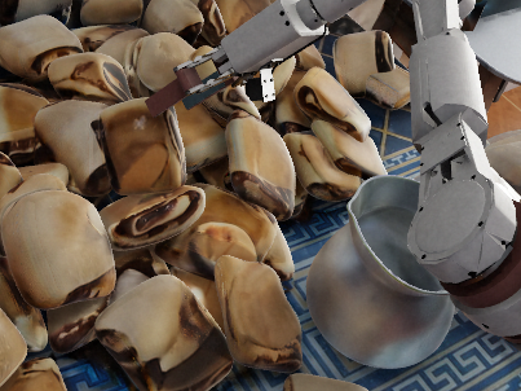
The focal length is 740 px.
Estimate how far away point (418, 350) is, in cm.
78.3
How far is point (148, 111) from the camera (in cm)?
82.2
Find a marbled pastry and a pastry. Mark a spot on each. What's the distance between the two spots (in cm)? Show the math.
Marbled pastry: pixel (172, 334), depth ≈ 72.8 cm
Pastry: pixel (135, 137), depth ≈ 82.9 cm
Offset across the image ≈ 20.2 cm
Depth offset = 82.9 − 72.8 = 10.1 cm
Total distance = √(offset across the image² + depth offset²) = √(20.2² + 10.1²) = 22.6 cm
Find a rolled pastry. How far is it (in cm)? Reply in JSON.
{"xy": [255, 157], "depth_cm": 88.7}
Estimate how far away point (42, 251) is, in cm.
68.2
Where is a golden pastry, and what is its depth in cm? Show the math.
Position in the image: (256, 289)
Edges: (249, 261), (270, 370)
Span in pixels = √((270 − 249)² + (370 − 261)²) = 111 px
Real span ≈ 11.5 cm
Depth = focal length × real span / span in pixels = 740 × 11.5 / 111 = 76.7 cm
